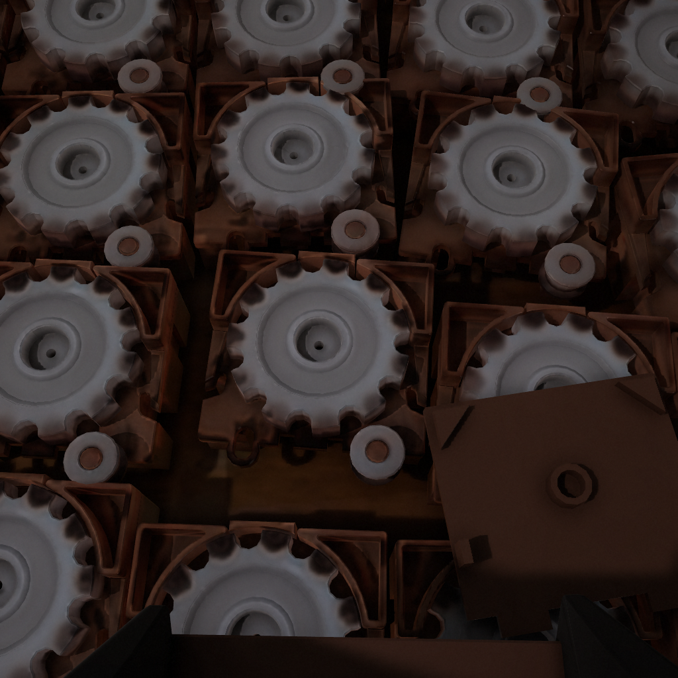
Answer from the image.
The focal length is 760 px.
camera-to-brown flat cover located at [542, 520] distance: 6.7 in
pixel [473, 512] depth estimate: 6.7 in
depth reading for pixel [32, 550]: 6.8 in
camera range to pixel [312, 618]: 6.5 in
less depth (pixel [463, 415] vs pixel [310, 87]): pixel [463, 415]
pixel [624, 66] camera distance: 8.9 in
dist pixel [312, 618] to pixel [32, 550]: 2.6 in
